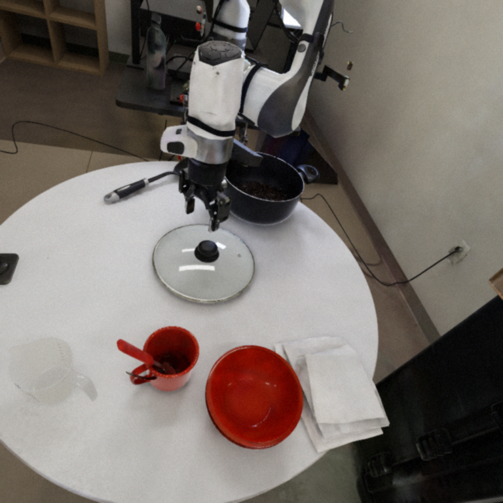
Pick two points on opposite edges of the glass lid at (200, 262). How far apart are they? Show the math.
Actual size ≈ 24.6 cm
Opposite edges: (153, 251), (254, 275)
Apparent size = √((254 - 153)² + (275 - 251)²) = 104 px
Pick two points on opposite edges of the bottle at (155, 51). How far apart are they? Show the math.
Actual size ≈ 5.6 cm
Opposite edges: (146, 51), (165, 51)
Apparent size = 165 - 146 = 19 px
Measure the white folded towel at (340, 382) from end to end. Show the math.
Actual size ≈ 13.4 cm
Opposite edges: (331, 350), (351, 421)
Apparent size = √((351 - 331)² + (421 - 350)²) = 74 px
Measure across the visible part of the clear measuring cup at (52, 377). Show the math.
Actual size ≈ 10.3 cm
Opposite edges: (49, 337), (54, 403)
Apparent size = √((54 - 49)² + (403 - 337)²) = 66 px
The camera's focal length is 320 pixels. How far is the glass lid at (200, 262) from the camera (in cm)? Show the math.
Distance from the camera = focal length × actual size / apparent size = 320 × 24.6 / 104 = 75.7 cm
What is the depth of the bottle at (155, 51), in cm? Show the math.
Distance from the camera = focal length × actual size / apparent size = 320 × 5.6 / 19 = 94.3 cm
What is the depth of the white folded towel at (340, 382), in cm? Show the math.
Distance from the camera = focal length × actual size / apparent size = 320 × 13.4 / 74 = 57.9 cm
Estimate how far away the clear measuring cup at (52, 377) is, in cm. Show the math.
Distance from the camera = focal length × actual size / apparent size = 320 × 10.3 / 66 = 49.9 cm
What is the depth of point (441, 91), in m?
1.721
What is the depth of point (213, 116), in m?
0.523
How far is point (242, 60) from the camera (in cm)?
49.4
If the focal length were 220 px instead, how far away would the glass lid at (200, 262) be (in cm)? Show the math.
Distance from the camera = focal length × actual size / apparent size = 220 × 24.6 / 104 = 52.0 cm
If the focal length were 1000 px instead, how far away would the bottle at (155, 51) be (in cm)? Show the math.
Distance from the camera = focal length × actual size / apparent size = 1000 × 5.6 / 19 = 294.7 cm
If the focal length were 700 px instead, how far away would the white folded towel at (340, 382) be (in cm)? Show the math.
Distance from the camera = focal length × actual size / apparent size = 700 × 13.4 / 74 = 126.8 cm
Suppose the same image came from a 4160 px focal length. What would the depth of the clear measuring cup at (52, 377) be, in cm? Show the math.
Distance from the camera = focal length × actual size / apparent size = 4160 × 10.3 / 66 = 649.2 cm
